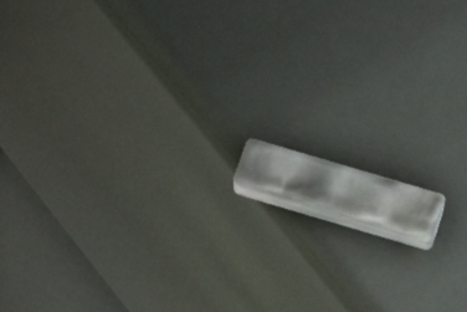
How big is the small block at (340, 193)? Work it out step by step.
Real size ~ 4.8 cm
Endpoints: (238, 164), (439, 223)
Size in pixels = sqrt((439 - 238)**2 + (223 - 164)**2) = 209 px
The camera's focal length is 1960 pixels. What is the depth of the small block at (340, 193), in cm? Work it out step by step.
Distance = focal length * real size / size in pixels = 1960 * 4.8 / 209 = 45.0 cm
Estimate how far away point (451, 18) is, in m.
0.473
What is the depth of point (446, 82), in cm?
46.6
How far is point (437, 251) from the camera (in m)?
0.450
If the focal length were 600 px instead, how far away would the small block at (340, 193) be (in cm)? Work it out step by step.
Distance = focal length * real size / size in pixels = 600 * 4.8 / 209 = 13.8 cm
